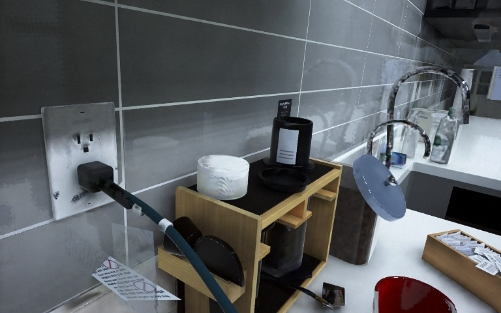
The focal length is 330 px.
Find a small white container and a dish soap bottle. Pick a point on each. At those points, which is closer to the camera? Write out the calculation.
Small white container: pixel (224, 172), depth ≈ 38.8 cm
Dish soap bottle: pixel (438, 154), depth ≈ 133.0 cm
Depths: 38.8 < 133.0
Closer to the camera: small white container
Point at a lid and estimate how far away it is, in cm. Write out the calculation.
Position in the image: (383, 182)
Edge pixels: (360, 156), (399, 219)
Size in pixels = sqrt((399 - 360)^2 + (219 - 156)^2) = 74 px
Actual size ≈ 13.2 cm
Distance = focal length * actual size / size in pixels = 330 * 13.2 / 74 = 58.9 cm
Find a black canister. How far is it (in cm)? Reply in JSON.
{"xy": [282, 154], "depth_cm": 51.6}
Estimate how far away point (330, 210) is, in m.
0.582
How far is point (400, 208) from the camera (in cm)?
61.5
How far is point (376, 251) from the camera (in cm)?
67.1
